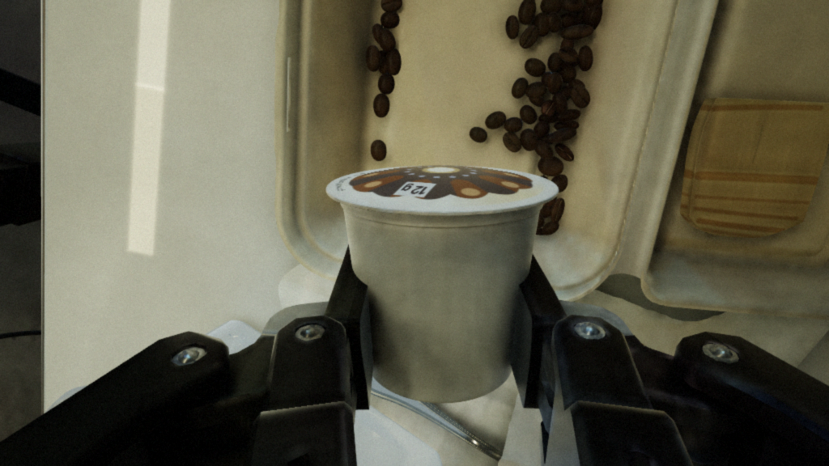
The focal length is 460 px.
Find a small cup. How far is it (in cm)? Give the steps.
Position in the image: (430, 344)
Opposite edges: (442, 165), (442, 402)
Apparent span = 402 - 165 = 237 px
Real span ~ 5.1 cm
Distance from the camera = focal length * real span / apparent span = 460 * 5.1 / 237 = 9.9 cm
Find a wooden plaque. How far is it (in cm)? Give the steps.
Position in the image: (758, 157)
Opposite edges: (751, 237), (758, 99)
Apparent span = sqrt((758 - 751)**2 + (237 - 99)**2) = 138 px
Real span ~ 6.7 cm
Distance from the camera = focal length * real span / apparent span = 460 * 6.7 / 138 = 22.3 cm
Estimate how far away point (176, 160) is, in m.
0.243
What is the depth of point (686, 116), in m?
0.190
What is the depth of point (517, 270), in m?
0.094
